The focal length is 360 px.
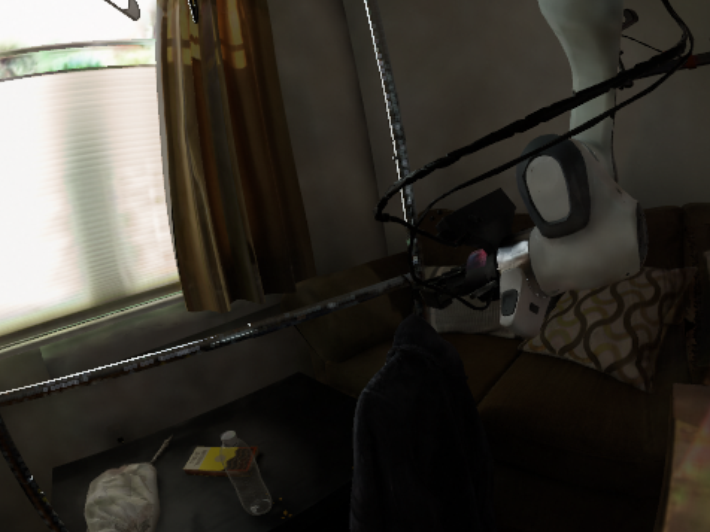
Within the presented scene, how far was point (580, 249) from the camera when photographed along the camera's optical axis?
0.316m

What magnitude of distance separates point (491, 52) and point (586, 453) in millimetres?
1690

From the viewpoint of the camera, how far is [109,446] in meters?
0.988

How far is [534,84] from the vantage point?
136.1 cm

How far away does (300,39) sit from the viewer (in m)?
1.643

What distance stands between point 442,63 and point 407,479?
1.868 meters

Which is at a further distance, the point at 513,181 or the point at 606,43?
the point at 513,181

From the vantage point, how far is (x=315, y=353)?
135.9 cm

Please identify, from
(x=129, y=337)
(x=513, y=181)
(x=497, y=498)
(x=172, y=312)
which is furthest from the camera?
(x=513, y=181)

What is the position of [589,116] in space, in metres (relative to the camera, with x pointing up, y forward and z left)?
(0.188, 0.361, -0.302)

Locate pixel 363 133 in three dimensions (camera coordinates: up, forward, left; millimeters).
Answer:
(805, 2072, -53)

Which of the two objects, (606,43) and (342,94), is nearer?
(606,43)

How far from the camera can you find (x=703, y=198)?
956 mm

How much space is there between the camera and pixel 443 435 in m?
0.575

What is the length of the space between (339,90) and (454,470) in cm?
194.2

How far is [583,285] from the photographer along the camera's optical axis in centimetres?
33.2

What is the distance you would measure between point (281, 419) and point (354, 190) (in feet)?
4.530
